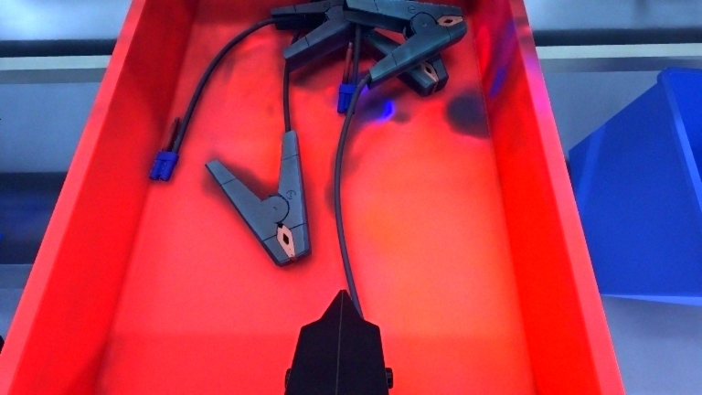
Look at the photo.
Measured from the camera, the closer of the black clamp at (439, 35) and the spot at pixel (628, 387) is the black clamp at (439, 35).
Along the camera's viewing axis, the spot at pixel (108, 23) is 41.4 inches out.
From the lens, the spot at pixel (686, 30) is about 40.5 inches away.
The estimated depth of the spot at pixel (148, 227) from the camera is 10.5 inches.
